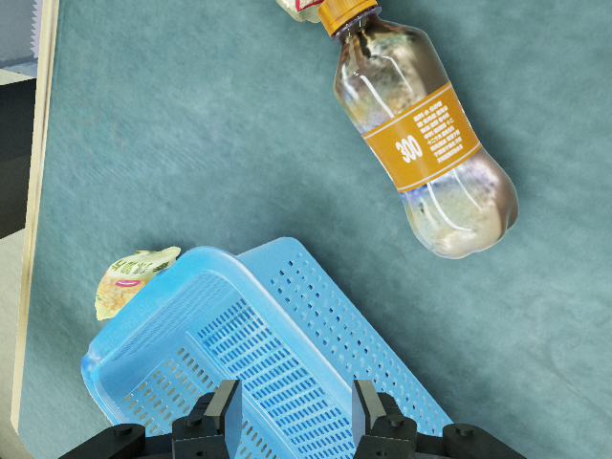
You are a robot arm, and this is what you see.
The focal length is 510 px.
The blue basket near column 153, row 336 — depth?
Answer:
17.5 in
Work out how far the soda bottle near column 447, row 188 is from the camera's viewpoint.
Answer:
10.6 in
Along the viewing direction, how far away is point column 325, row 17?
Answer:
10.8 in
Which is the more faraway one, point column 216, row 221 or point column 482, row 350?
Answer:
point column 216, row 221
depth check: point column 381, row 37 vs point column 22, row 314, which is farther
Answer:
point column 22, row 314
